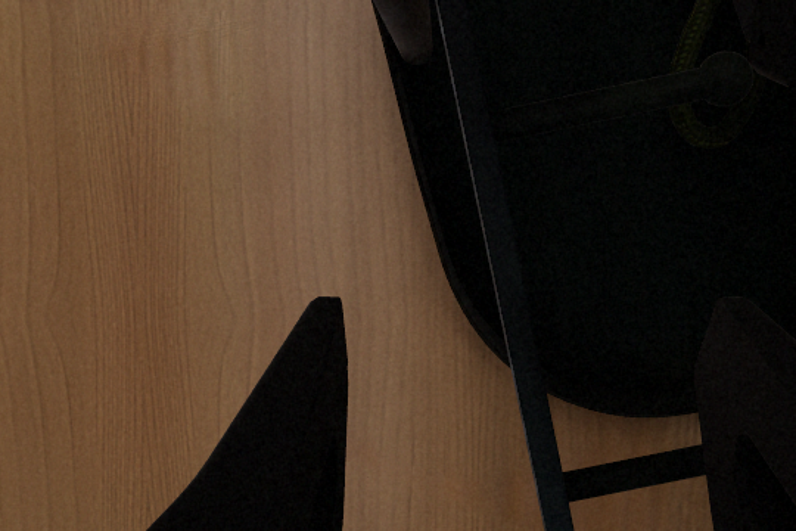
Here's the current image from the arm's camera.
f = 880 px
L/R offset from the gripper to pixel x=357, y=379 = Left 4 centimetres
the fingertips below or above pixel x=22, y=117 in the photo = Below
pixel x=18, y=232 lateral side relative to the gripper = Left
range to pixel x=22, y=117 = 33 centimetres
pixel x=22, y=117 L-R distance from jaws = Left 16 centimetres
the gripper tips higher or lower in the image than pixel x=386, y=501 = Higher
